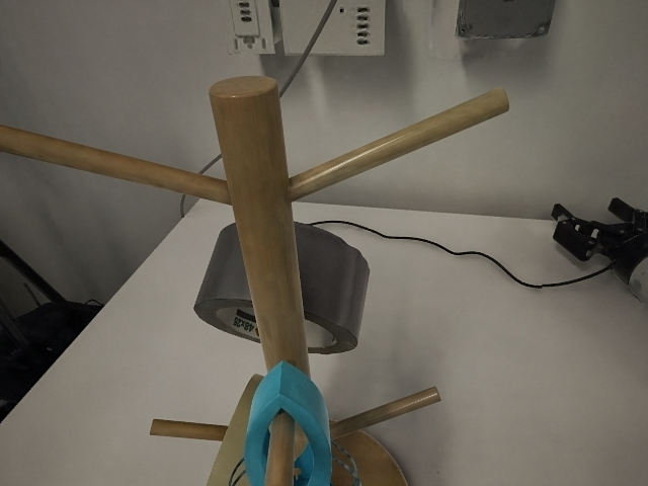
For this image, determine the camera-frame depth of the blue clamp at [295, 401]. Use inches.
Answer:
About 6.1 inches from the camera.
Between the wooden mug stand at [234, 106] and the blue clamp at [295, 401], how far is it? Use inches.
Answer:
About 4.2 inches, straight-line.
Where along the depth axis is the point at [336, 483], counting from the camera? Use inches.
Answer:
It's 13.8 inches away.
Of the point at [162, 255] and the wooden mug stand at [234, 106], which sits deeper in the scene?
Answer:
Looks like the point at [162, 255].
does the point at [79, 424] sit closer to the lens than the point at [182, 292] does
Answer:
Yes.
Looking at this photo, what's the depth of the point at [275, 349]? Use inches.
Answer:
Depth: 7.8 inches.
